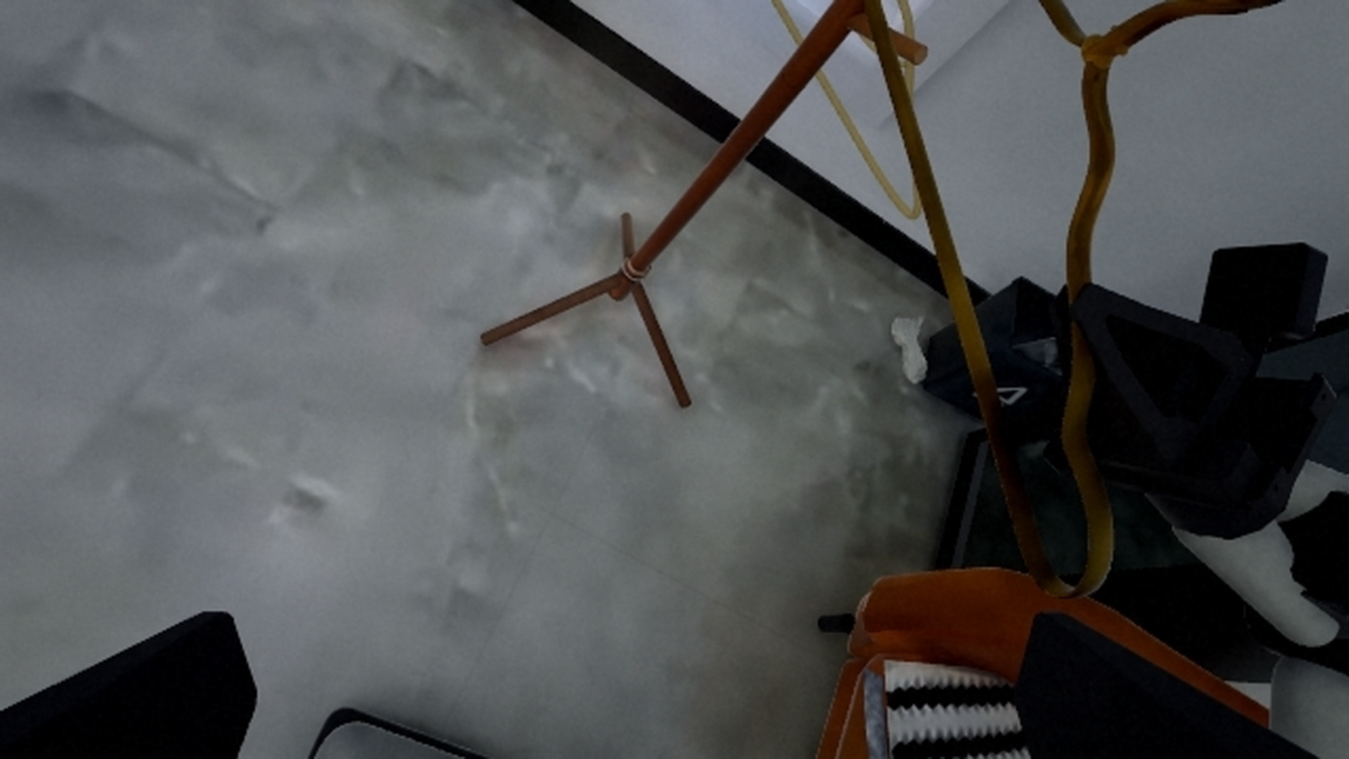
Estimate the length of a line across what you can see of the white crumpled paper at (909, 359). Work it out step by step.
Real span ≈ 15.0 cm
Edge pixels: (908, 318), (911, 383)
Apparent span = sqrt((911 - 908)^2 + (383 - 318)^2) = 65 px
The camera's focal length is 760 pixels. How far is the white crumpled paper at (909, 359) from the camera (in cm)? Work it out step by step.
Distance from the camera = focal length * real span / apparent span = 760 * 15.0 / 65 = 175.4 cm
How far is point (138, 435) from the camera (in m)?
1.098
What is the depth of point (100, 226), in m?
1.159
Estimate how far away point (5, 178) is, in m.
1.129
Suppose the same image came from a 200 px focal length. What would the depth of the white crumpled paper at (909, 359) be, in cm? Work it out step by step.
Distance from the camera = focal length * real span / apparent span = 200 * 15.0 / 65 = 46.2 cm
